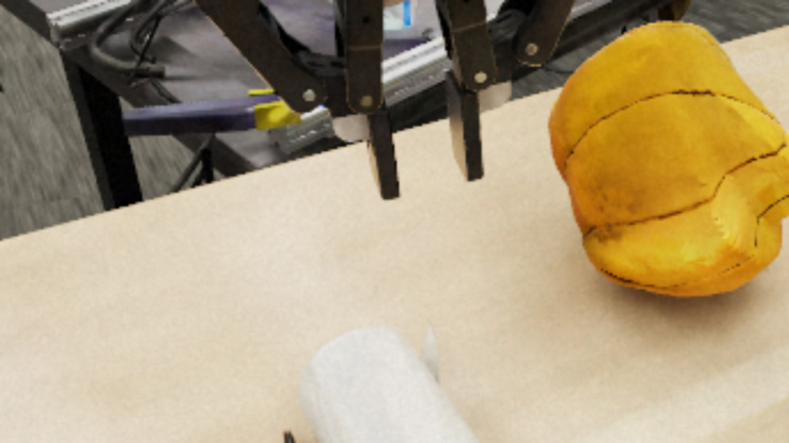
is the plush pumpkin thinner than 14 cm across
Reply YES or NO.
YES

